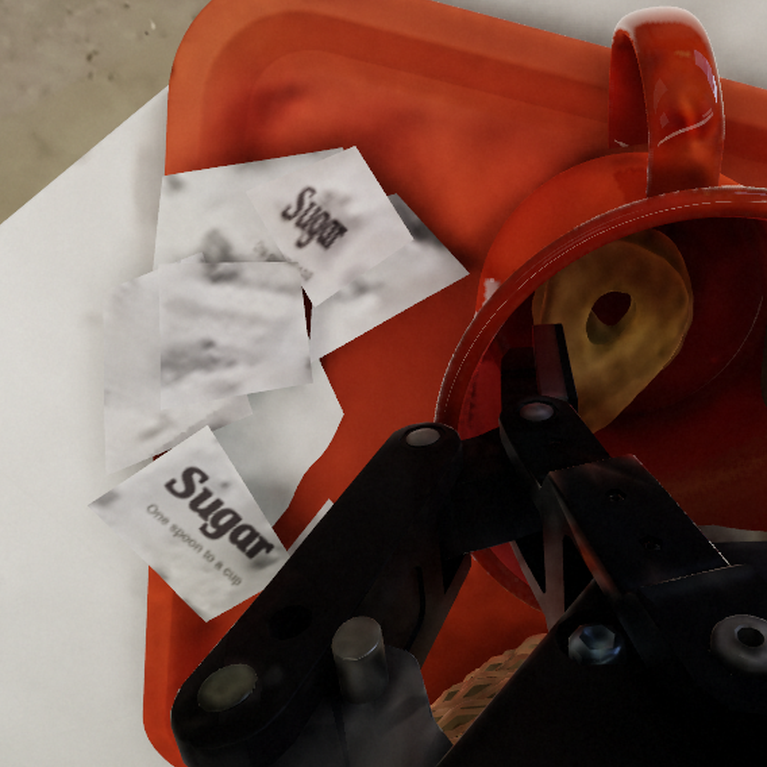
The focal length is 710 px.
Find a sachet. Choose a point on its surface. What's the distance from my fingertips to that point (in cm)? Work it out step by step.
Where the fingertips would meet: pixel (657, 358), depth ≈ 16.0 cm
Sachet: pixel (249, 350), depth ≈ 18.3 cm
Forward = object depth - fingertip depth = 18.3 - 16.0 = 2.3 cm
Right of the fingertips ≈ -9.9 cm
Down from the fingertips ≈ -0.3 cm
Distance = √(forward² + right² + down²) = √(2.3² + (-9.9)² + (-0.3)²) = 10.2 cm
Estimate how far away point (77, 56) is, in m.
0.993
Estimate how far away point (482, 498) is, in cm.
11.0
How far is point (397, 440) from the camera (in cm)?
10.8
